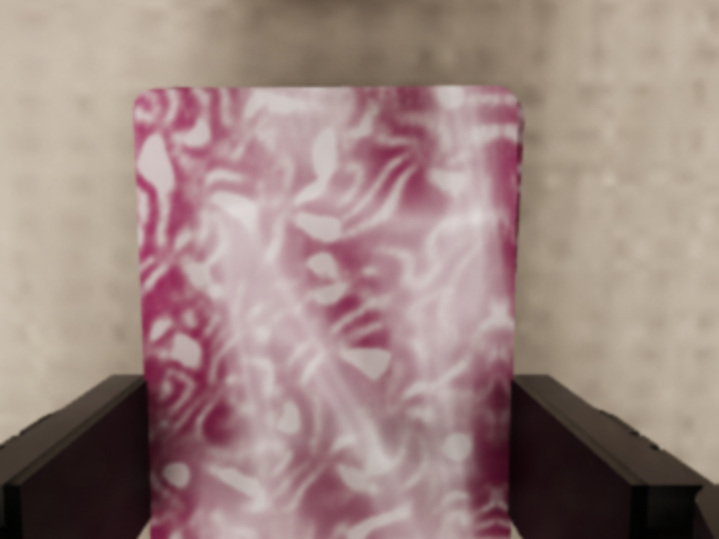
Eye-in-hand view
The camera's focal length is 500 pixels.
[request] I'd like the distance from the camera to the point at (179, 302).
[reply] It's about 0.074 metres away.
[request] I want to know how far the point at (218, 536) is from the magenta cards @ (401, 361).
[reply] The distance is about 0.040 metres.
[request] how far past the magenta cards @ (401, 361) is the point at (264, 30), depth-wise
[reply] Depth difference is 0.021 metres.
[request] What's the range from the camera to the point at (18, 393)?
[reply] 0.105 metres from the camera.
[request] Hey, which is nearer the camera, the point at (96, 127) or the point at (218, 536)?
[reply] The point at (218, 536).
